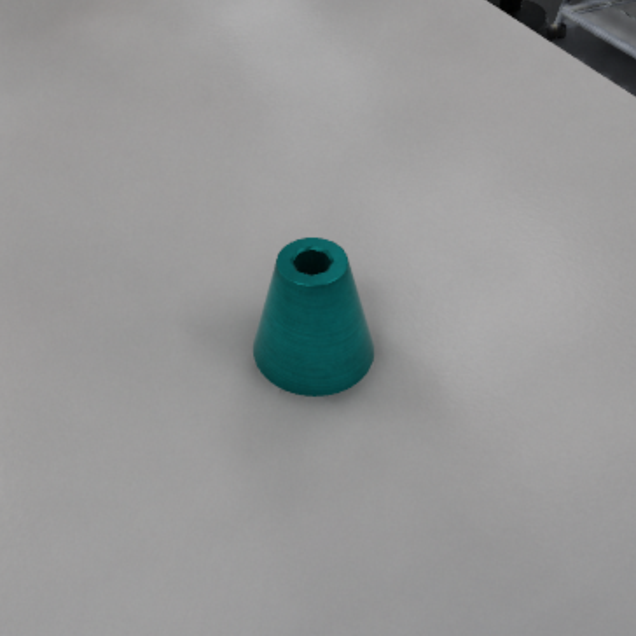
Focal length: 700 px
Of the vase located at (313,353) and pixel (280,77), the camera is farther from pixel (280,77).
Along the camera's viewing axis, pixel (465,21) is 49.9 cm out.
Straight-line distance, the vase located at (313,353) to pixel (142,144): 20.5 cm.
